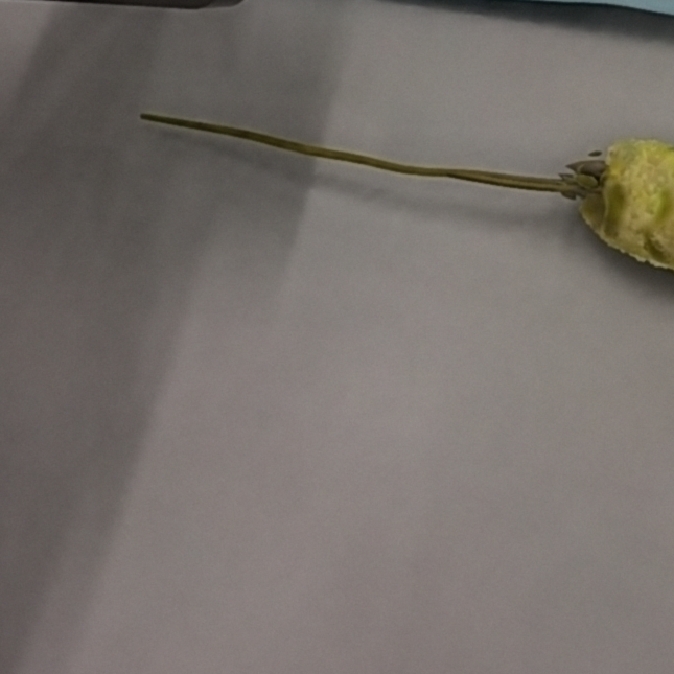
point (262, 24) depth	32.0 cm
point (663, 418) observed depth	25.5 cm
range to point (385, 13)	31.3 cm
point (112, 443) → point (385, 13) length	11.6 cm
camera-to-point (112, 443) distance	27.9 cm
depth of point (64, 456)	28.1 cm
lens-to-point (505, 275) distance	27.6 cm
